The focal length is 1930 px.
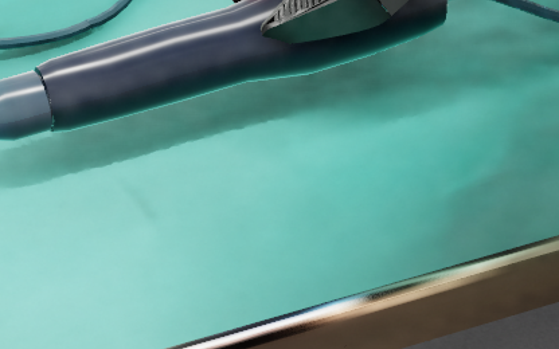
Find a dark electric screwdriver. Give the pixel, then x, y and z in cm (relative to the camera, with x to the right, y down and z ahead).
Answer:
[215, 61], at (-2.8, -4.9, 83.7)

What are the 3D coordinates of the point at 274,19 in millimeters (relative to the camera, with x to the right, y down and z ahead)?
(-2, -67, 836)

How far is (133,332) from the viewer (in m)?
0.768

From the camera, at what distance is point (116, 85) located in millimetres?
822

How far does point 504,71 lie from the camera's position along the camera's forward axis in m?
0.892

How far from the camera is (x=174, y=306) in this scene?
2.555ft

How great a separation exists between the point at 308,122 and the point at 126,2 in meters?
0.125

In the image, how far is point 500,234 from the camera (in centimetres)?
80.9

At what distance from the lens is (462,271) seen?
31.13 inches

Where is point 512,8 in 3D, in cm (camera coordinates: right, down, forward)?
(11.2, -8.0, 92.8)

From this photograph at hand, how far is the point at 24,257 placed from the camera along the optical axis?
31.54 inches

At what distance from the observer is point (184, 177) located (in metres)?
0.838

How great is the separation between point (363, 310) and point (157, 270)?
0.087 metres
